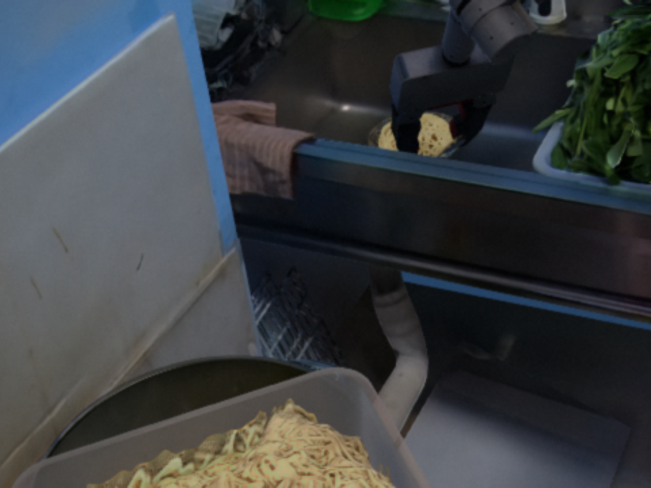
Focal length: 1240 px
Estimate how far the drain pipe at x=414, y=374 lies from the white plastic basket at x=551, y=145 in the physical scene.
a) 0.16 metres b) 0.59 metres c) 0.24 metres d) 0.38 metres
b)
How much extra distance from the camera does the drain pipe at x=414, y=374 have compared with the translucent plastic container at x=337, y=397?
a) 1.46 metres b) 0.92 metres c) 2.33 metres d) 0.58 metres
b)
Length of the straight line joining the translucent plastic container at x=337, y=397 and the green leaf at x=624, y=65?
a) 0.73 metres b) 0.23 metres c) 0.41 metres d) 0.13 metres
a)
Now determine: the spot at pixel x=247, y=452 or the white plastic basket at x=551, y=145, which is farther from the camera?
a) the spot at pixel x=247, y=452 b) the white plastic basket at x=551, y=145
b)
